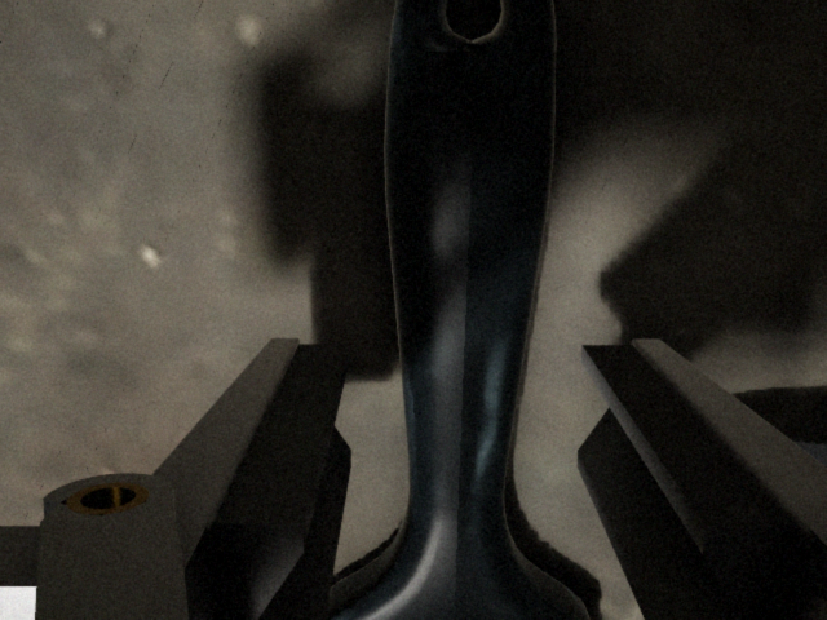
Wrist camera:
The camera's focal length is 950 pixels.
The spot at 341,122: left or right of the hand?
Left
To point directly at the spot at 423,574, which way does the arm need to shift in the wrist camera view, upward or downward?
Down
how far do I still have to push forward to be even with the spot at 436,535
Answer in mm.
~10 mm
Determine whether the gripper is lined up with the spot at 436,535 to a tolerance of 50 mm.
Yes
How far must you still advance to be level with the spot at 341,122, in mm?
~15 mm
Along the gripper's pointing direction, how far is the fingertip plane from the spot at 423,574, in mm?
~10 mm
How far laterally do the gripper fingers have to travel to be aligned with the spot at 423,574, in mm?
6 mm to the left
